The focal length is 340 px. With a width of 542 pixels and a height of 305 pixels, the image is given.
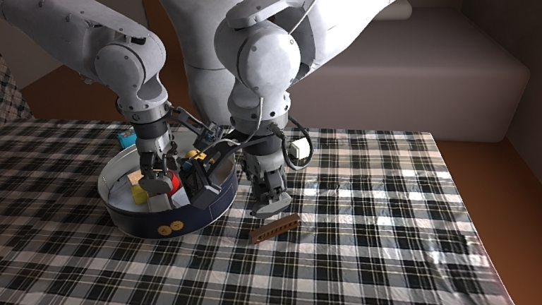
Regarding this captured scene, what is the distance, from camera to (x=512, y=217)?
1.576m

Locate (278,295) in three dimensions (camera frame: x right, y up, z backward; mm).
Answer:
(11, -211, -497)

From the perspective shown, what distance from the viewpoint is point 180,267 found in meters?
0.545

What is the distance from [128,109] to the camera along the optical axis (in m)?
0.542

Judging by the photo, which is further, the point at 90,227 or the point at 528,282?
the point at 528,282

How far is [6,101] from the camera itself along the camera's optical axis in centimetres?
119.6

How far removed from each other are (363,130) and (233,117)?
0.502m

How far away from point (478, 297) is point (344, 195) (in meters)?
0.266

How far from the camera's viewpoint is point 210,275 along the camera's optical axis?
53.0 centimetres

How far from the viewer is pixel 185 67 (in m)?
0.896

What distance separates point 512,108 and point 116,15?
2.099 m

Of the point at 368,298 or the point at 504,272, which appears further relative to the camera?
the point at 504,272

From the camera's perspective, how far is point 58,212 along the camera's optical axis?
2.180 ft

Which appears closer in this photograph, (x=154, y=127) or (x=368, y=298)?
(x=368, y=298)

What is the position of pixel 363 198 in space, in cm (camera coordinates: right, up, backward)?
(18.0, -8.8, -65.3)

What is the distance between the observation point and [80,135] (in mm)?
900

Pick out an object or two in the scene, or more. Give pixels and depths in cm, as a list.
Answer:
- brown comb (270, 229): 56.9 cm

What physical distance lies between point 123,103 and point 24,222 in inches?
13.29
